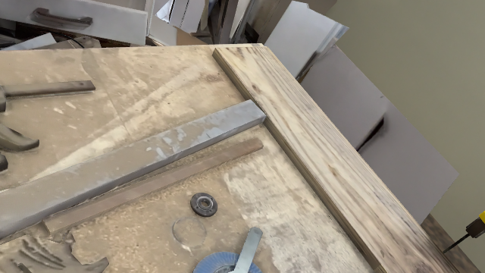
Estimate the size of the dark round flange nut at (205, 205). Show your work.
True size ≈ 4.1 cm
Opposite edges: (190, 205), (217, 205)
Size in pixels = 217 − 190 = 27 px
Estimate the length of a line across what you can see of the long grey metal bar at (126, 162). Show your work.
True size ≈ 5.1 cm
Opposite edges: (120, 147), (134, 180)
Size in pixels = √((134 − 120)² + (180 − 147)²) = 36 px
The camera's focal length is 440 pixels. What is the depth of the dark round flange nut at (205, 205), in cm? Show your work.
Distance = focal length × true size / size in pixels = 440 × 4.1 / 27 = 66.8 cm
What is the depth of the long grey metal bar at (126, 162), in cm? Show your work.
Distance = focal length × true size / size in pixels = 440 × 5.1 / 36 = 62.3 cm
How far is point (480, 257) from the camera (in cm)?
222.6
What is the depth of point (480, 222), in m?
0.733
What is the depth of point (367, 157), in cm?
208.1
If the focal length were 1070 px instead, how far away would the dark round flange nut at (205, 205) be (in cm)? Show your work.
Distance = focal length × true size / size in pixels = 1070 × 4.1 / 27 = 162.5 cm
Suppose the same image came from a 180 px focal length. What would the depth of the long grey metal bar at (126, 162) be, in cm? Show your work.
Distance = focal length × true size / size in pixels = 180 × 5.1 / 36 = 25.5 cm
